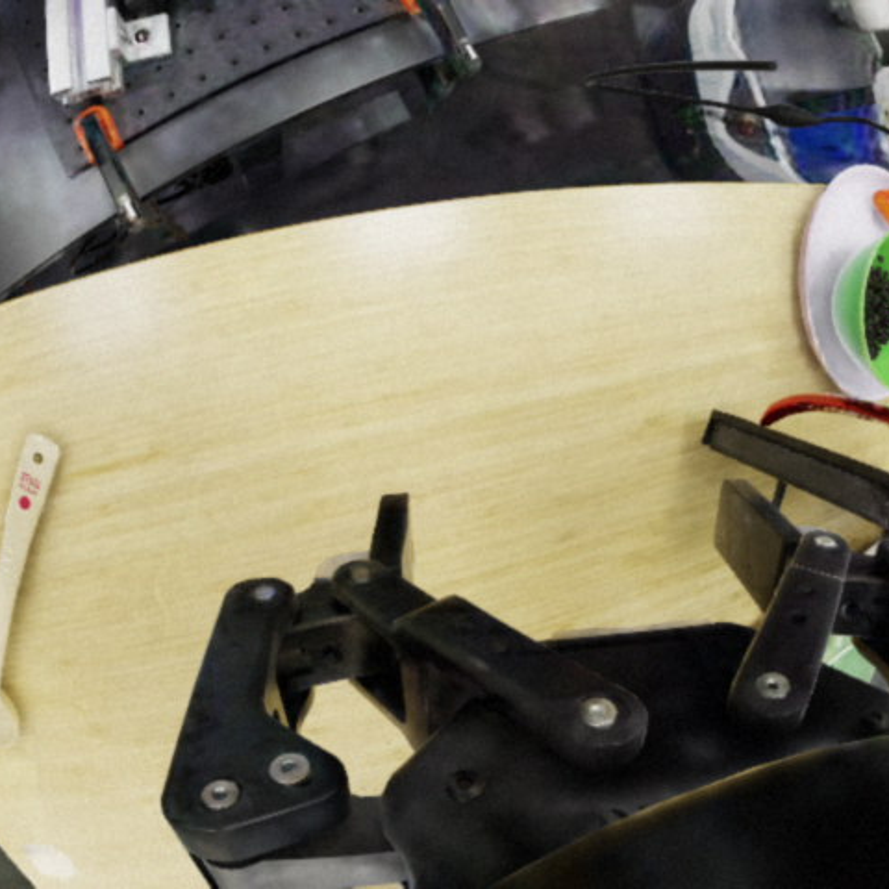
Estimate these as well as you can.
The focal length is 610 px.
<question>How far should I advance the hand so its fingertips are level with the spot at (141,99) (cm)?</question>
<answer>approx. 25.1 cm</answer>
<question>How far should I advance the hand so its fingertips are level with the spot at (163,152) (cm)?</question>
<answer>approx. 26.4 cm</answer>
<question>How far should I advance the hand so its fingertips are level with the spot at (350,352) (cm)?</question>
<answer>approx. 25.1 cm</answer>
<question>Must the end effector translate rightward to align with the spot at (163,152)? Answer yes or no.</question>
<answer>no</answer>
<question>If the gripper were to line up with the spot at (141,99), would it shift left or right?</question>
<answer>left</answer>
